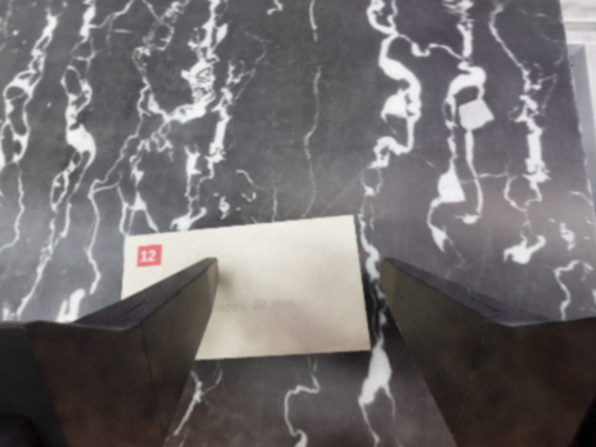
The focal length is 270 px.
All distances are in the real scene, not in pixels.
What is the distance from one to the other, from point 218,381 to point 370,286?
0.316 feet

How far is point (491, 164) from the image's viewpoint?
0.532 feet

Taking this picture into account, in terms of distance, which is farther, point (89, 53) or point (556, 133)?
point (89, 53)

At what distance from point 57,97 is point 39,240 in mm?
109

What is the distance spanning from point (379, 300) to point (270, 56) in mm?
178

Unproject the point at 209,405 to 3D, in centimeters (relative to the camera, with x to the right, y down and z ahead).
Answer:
(-4.7, 9.5, 14.4)

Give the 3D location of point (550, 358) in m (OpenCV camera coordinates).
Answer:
(0.044, 0.024, 0.050)

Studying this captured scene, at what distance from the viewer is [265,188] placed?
0.556 ft

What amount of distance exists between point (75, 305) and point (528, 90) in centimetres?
30.5

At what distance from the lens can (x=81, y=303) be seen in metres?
0.16

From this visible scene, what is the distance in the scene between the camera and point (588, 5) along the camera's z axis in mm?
189

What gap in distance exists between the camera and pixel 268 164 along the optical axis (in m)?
0.17

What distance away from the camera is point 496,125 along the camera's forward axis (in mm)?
167

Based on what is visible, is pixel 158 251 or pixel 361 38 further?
pixel 361 38

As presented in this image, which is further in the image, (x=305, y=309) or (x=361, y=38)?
(x=361, y=38)

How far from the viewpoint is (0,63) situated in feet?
0.70

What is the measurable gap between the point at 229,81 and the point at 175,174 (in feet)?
0.25

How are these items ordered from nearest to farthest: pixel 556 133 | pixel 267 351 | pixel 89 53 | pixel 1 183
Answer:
pixel 267 351 → pixel 556 133 → pixel 1 183 → pixel 89 53

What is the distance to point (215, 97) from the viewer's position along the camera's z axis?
0.619ft

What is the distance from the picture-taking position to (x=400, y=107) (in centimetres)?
17.5

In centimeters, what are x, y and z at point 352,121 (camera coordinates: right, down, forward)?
(3.4, -6.5, 17.6)

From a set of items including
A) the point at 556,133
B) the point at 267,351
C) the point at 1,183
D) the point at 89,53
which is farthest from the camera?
the point at 89,53

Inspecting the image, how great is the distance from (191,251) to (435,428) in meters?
0.14
